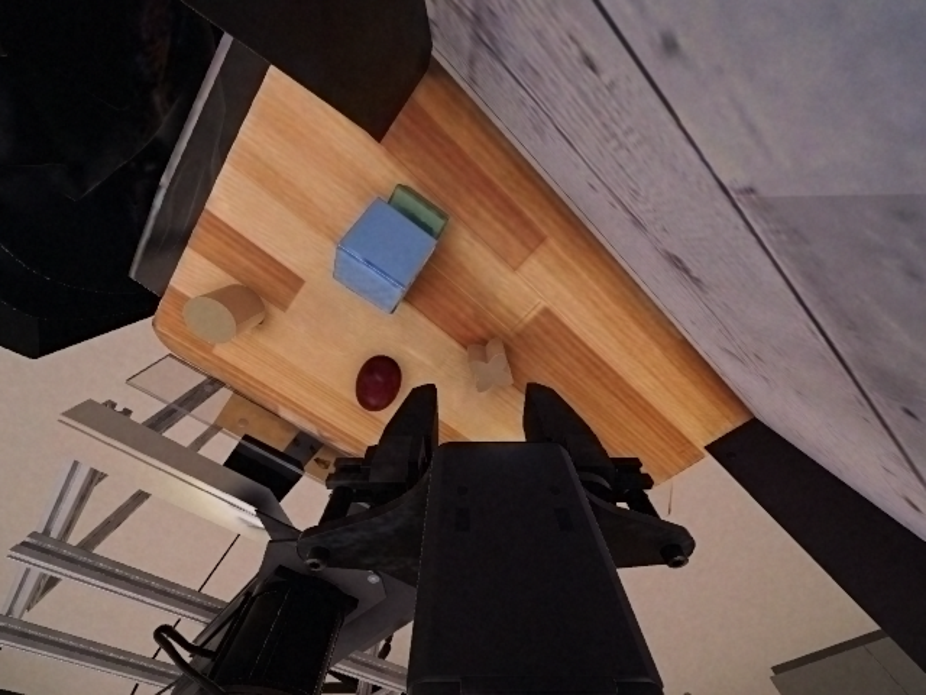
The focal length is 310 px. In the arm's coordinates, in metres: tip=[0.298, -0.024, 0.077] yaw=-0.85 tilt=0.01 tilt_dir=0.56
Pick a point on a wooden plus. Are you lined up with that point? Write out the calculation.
Wooden plus: at (489, 358)
Where the gripper would land: (474, 333)
Gap right in the picture ≈ 0.009 m
Gap up in the picture ≈ -0.008 m
Picture right, in the arm's axes = (cos(yaw), sin(yaw)) = (cos(-0.85), sin(-0.85)) = (0.660, -0.751)
Picture up, in the arm's axes = (-sin(yaw), cos(yaw)) = (0.751, 0.660)
Move = gap right × picture right + gap up × picture up = 0.009 × (0.660, -0.751) + (-0.008) × (0.751, 0.660) = (0.000, -0.012) m
Target = tip + move = (0.298, -0.024) + (0.000, -0.012) = (0.298, -0.036) m
Distance to move = √(0.000² + (-0.012)²) = 0.012 m
Lined up (within 0.02 m)? 0.012 < 0.02, so yes
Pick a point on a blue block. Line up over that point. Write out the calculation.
Blue block: at (392, 262)
Where the gripper would land: (474, 333)
Gap right in the picture ≈ -0.034 m
Gap up in the picture ≈ 0.061 m
Picture right, in the arm's axes = (cos(yaw), sin(yaw)) = (cos(-0.85), sin(-0.85)) = (0.660, -0.751)
Picture up, in the arm's axes = (-sin(yaw), cos(yaw)) = (0.751, 0.660)
Move = gap right × picture right + gap up × picture up = -0.034 × (0.660, -0.751) + 0.061 × (0.751, 0.660) = (0.023, 0.066) m
Target = tip + move = (0.298, -0.024) + (0.023, 0.066) = (0.321, 0.042) m
Distance to move = √(0.023² + 0.066²) = 0.070 m
Lined up before moving (within 0.02 m)? 0.070 ≥ 0.02, so no
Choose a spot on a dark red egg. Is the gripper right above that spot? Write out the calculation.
Dark red egg: at (382, 391)
Where the gripper would land: (474, 333)
Gap right in the picture ≈ -0.064 m
Gap up in the picture ≈ -0.038 m
Picture right, in the arm's axes = (cos(yaw), sin(yaw)) = (cos(-0.85), sin(-0.85)) = (0.660, -0.751)
Picture up, in the arm's axes = (-sin(yaw), cos(yaw)) = (0.751, 0.660)
Move = gap right × picture right + gap up × picture up = -0.064 × (0.660, -0.751) + (-0.038) × (0.751, 0.660) = (-0.071, 0.023) m
Target = tip + move = (0.298, -0.024) + (-0.071, 0.023) = (0.227, -0.001) m
Distance to move = √((-0.071)² + 0.023²) = 0.075 m
Lined up (within 0.02 m)? 0.075 ≥ 0.02, so no
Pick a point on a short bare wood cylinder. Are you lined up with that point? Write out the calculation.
Short bare wood cylinder: at (224, 325)
Where the gripper would land: (474, 333)
Gap right in the picture ≈ -0.145 m
Gap up in the picture ≈ 0.018 m
Picture right, in the arm's axes = (cos(yaw), sin(yaw)) = (cos(-0.85), sin(-0.85)) = (0.660, -0.751)
Picture up, in the arm's axes = (-sin(yaw), cos(yaw)) = (0.751, 0.660)
Move = gap right × picture right + gap up × picture up = -0.145 × (0.660, -0.751) + 0.018 × (0.751, 0.660) = (-0.082, 0.121) m
Target = tip + move = (0.298, -0.024) + (-0.082, 0.121) = (0.216, 0.097) m
Distance to move = √((-0.082)² + 0.121²) = 0.146 m
Lined up (within 0.02 m)? 0.146 ≥ 0.02, so no
